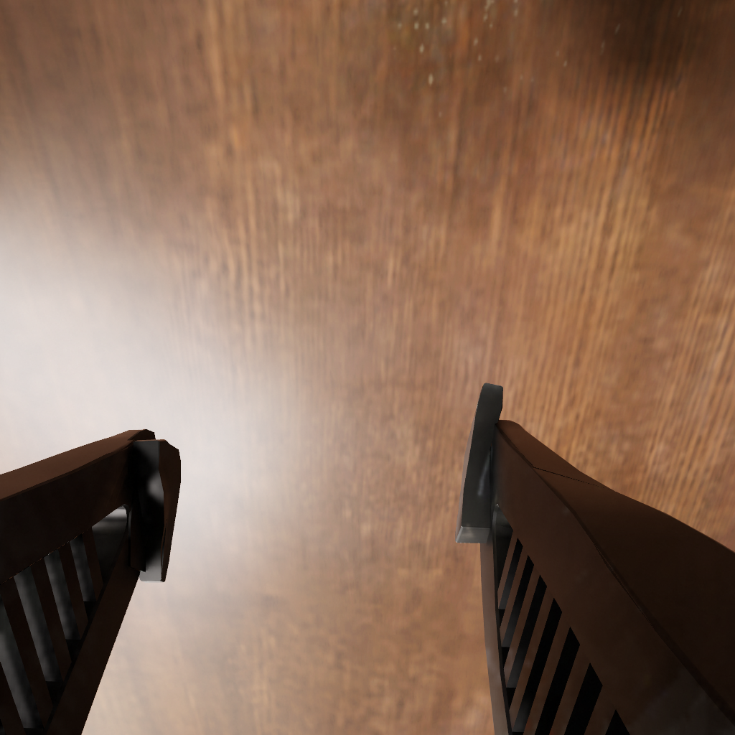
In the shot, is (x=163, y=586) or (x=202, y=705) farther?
(x=202, y=705)

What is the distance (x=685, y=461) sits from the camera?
190 mm

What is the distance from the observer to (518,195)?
5.92 inches

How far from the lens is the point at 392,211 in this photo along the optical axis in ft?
0.500

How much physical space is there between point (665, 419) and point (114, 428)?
187 mm

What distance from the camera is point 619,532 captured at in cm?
4.6

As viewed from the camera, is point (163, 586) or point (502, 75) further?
point (163, 586)

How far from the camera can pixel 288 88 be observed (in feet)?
0.456

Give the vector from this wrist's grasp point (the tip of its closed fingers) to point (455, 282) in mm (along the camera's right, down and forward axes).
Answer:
(35, -42, 65)

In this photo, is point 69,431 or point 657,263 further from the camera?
point 69,431

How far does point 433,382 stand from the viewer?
0.177 metres

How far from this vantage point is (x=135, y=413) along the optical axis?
0.598ft

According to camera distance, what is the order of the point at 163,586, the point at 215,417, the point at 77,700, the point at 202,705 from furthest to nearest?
the point at 202,705, the point at 163,586, the point at 215,417, the point at 77,700

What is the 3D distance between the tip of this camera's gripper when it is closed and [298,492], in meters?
0.106

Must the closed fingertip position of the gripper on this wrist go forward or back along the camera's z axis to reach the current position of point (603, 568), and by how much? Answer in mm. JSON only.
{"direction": "back", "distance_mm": 54}

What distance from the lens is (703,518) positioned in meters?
0.202

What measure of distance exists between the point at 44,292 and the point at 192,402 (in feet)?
0.179

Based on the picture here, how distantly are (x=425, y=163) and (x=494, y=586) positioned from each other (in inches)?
4.34

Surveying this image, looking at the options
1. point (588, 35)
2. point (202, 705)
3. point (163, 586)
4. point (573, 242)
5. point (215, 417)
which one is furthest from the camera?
point (202, 705)

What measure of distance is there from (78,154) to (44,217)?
0.021m

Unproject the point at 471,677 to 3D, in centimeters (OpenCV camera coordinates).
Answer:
(4.6, 13.9, 24.3)

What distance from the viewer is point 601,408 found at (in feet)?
0.593

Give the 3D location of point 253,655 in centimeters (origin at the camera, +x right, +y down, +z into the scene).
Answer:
(-5.0, 12.6, 23.7)

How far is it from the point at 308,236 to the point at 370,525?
110mm

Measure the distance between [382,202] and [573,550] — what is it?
120 mm

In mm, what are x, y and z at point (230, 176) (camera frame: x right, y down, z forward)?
(-38, -52, 148)

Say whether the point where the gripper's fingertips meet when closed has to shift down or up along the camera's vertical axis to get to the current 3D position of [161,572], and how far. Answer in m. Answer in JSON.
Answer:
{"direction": "down", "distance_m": 0.018}
